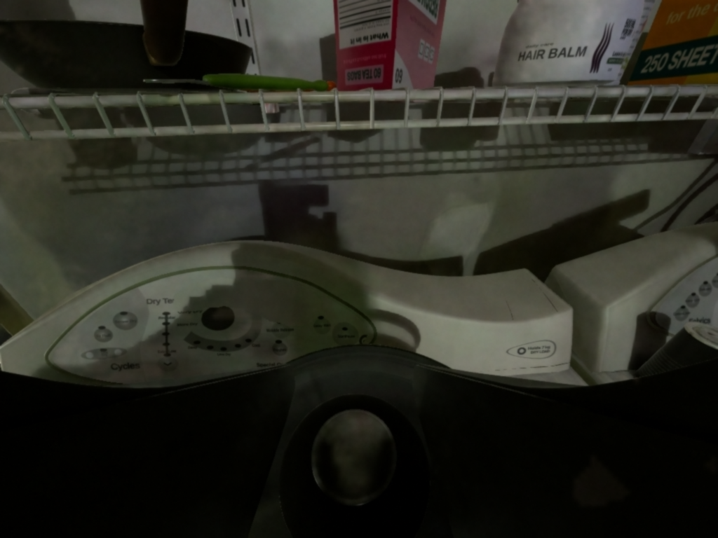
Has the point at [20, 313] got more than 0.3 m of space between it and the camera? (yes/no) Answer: Yes.
